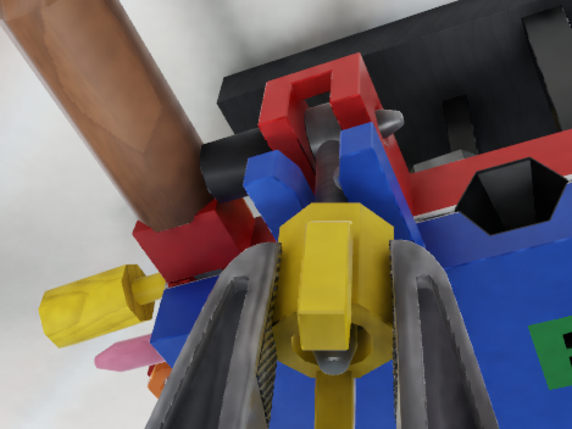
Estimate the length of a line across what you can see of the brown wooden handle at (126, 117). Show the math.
Physical span ~ 2.0 cm
Endpoints: (84, 144), (171, 89)
Apparent span = sqrt((171 - 84)**2 + (144 - 89)**2) = 103 px
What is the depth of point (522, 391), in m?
0.167
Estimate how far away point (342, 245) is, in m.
0.096
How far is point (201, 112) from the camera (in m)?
0.259
